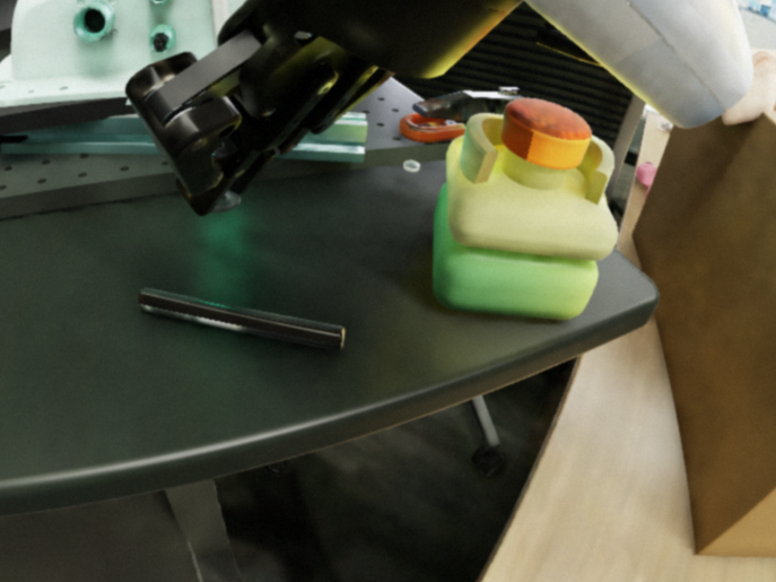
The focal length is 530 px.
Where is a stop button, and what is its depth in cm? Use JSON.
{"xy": [499, 257], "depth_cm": 21.3}
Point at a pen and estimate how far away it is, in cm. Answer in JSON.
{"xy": [146, 298], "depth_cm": 21.3}
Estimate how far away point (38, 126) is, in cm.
27.9
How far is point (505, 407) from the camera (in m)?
1.285
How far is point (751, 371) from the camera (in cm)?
30.7
